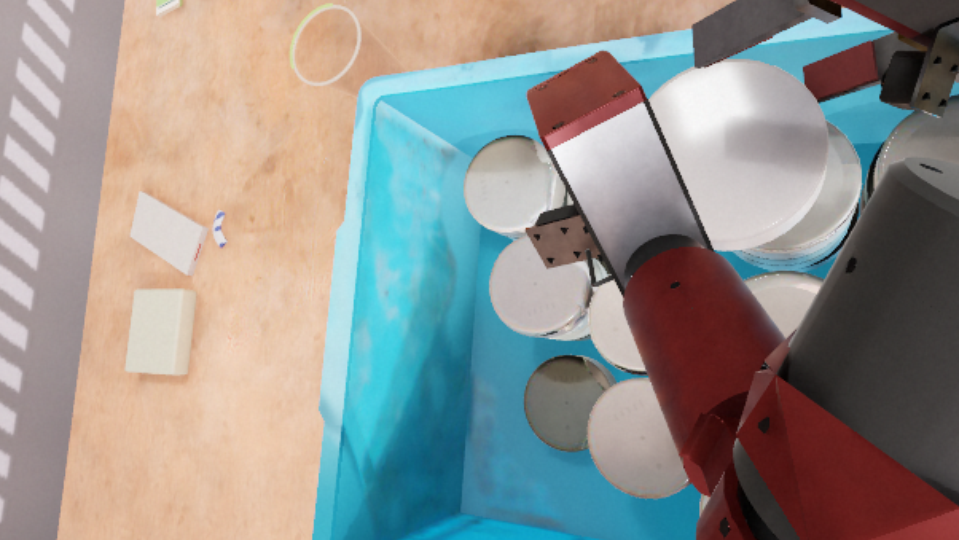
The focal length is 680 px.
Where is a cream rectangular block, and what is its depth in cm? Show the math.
Pixel: (163, 309)
Opposite edges: (156, 374), (165, 288)
Size in pixels = √((165 - 156)² + (374 - 288)²) = 86 px
True size ≈ 12.0 cm
Depth = focal length · true size / size in pixels = 680 · 12.0 / 86 = 94.9 cm
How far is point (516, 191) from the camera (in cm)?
63.4
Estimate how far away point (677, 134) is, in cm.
42.4
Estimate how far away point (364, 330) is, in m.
0.580
